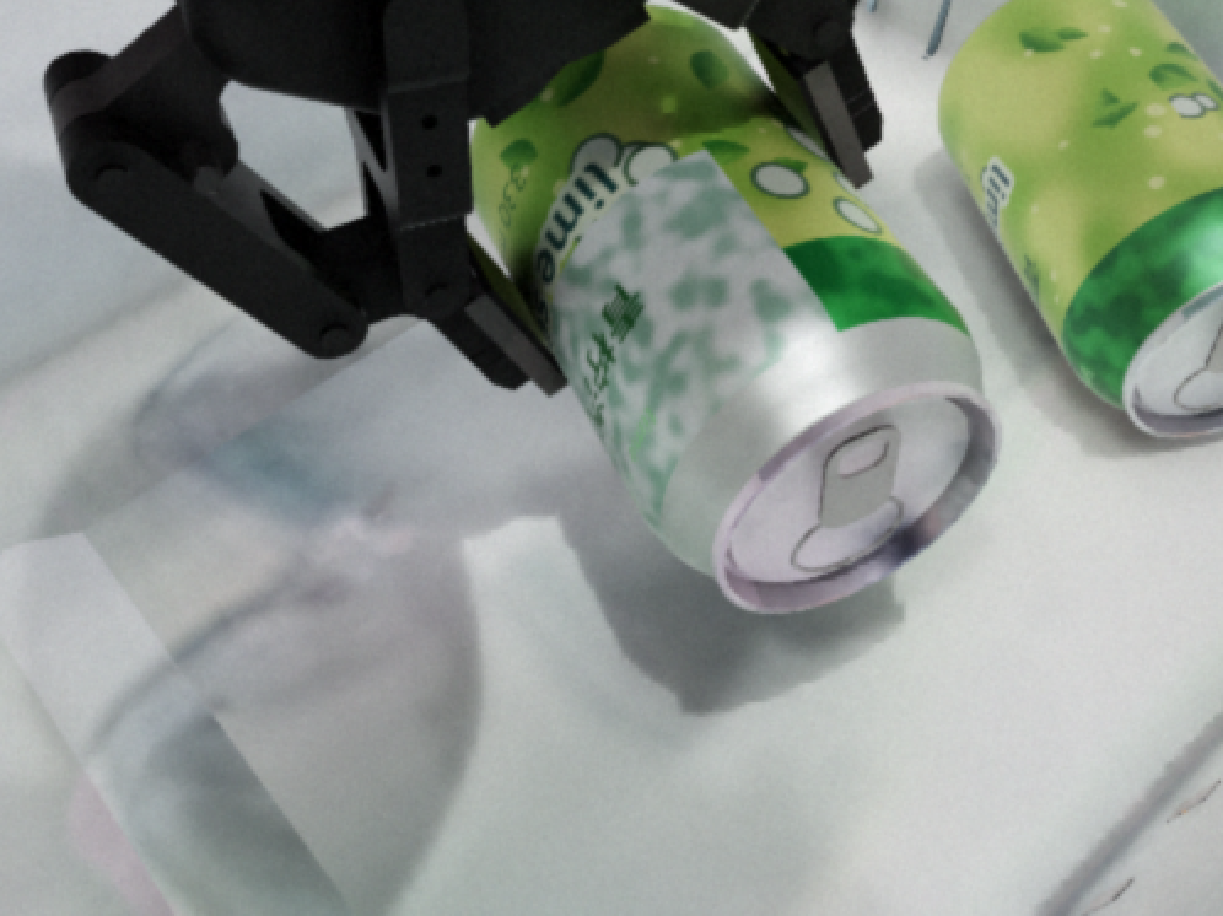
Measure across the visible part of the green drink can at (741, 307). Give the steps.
True size ≈ 6.1 cm
Edge pixels: (587, 414), (876, 215)
Size in the image = sqrt((876 - 587)^2 + (414 - 215)^2) = 351 px
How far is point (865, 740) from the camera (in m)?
0.271
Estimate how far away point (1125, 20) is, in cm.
31.5
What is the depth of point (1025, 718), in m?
0.272
